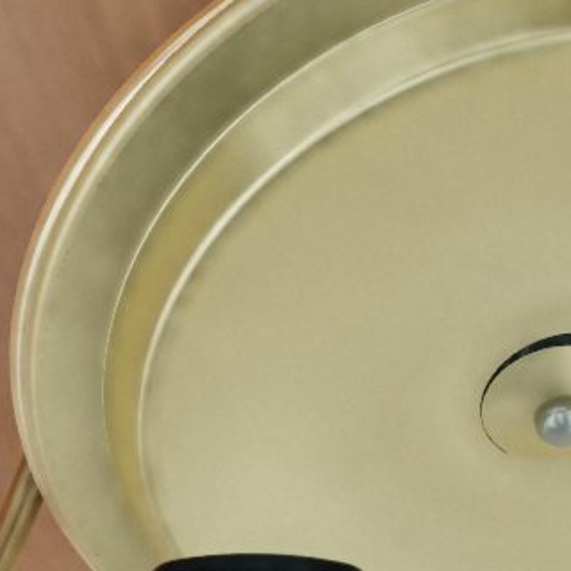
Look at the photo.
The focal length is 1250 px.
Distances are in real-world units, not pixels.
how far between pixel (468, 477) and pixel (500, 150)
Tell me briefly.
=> The distance is about 6.4 centimeters.
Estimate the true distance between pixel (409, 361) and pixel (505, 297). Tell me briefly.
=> 1.8 centimeters or so.
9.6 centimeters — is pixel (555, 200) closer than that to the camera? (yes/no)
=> no
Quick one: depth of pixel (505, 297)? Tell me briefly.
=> Pixel (505, 297) sits about 19.1 centimeters away.
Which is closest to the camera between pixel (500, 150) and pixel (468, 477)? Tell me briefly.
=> Pixel (500, 150) is closest.
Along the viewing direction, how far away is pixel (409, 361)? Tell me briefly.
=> 19.6 centimeters.
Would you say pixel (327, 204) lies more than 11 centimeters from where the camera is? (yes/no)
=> yes
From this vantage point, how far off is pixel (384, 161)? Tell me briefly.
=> Maybe 16.9 centimeters.
